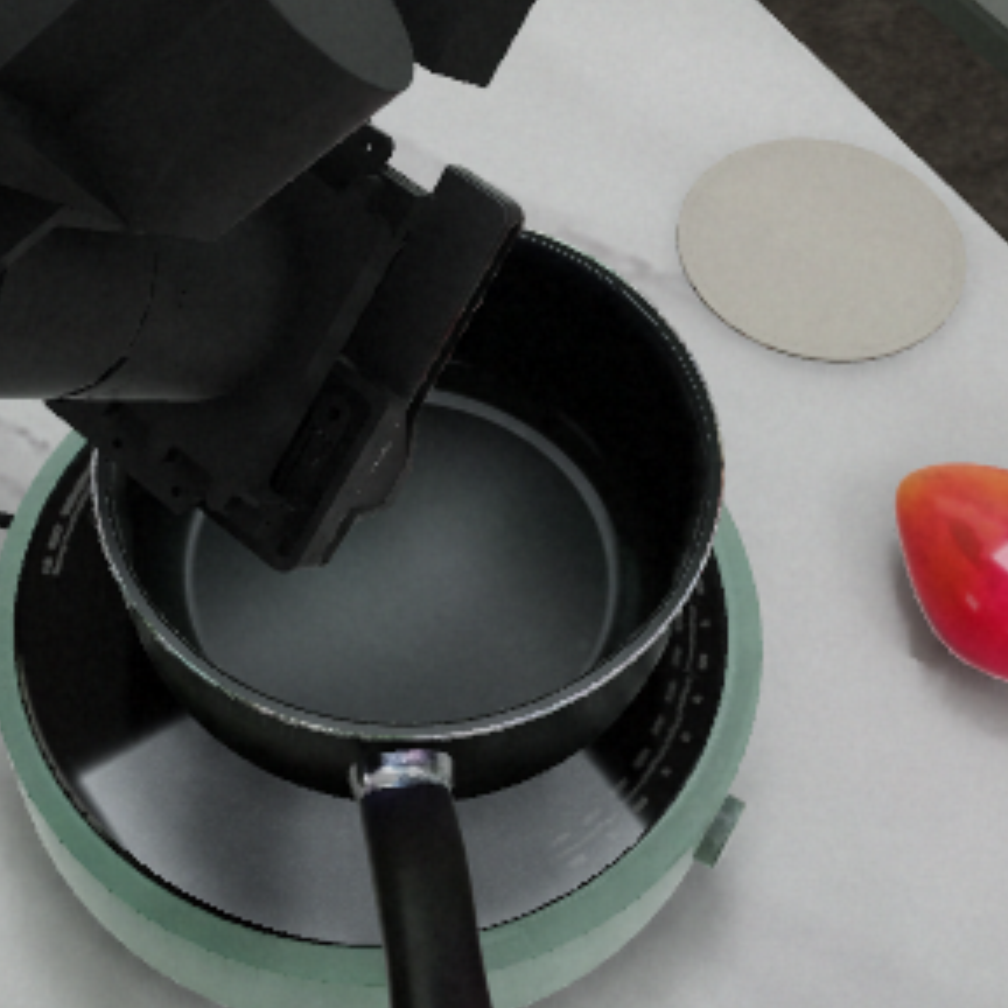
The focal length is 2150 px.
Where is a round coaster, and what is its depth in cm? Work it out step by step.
Pixel: (799, 211)
Endpoints: (683, 204), (958, 296)
Apparent span = sqrt((958 - 683)**2 + (296 - 204)**2) = 290 px
Actual span ~ 12.2 cm
Depth = focal length * actual span / apparent span = 2150 * 12.2 / 290 = 90.4 cm
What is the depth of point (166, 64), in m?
0.367
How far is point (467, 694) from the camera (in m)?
0.717
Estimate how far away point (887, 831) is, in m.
0.770
